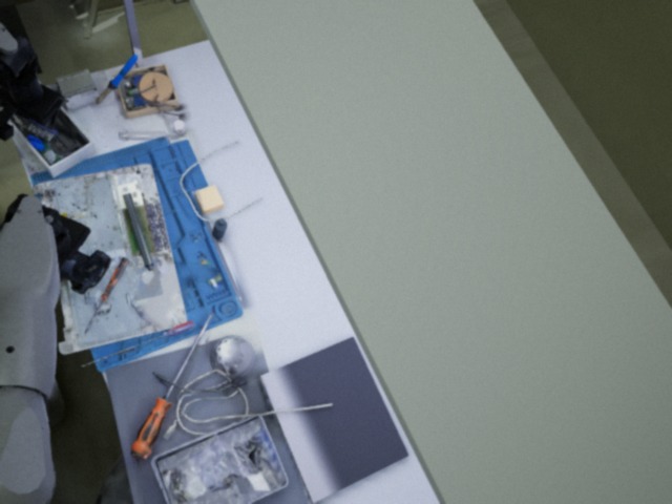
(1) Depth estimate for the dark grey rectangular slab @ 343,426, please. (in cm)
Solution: 128 centimeters
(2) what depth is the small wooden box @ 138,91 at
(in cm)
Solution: 147 centimeters
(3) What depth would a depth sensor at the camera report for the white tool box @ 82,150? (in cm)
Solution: 138 centimeters
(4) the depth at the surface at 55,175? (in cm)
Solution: 138 centimeters
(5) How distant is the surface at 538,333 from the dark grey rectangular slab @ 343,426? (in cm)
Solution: 70 centimeters
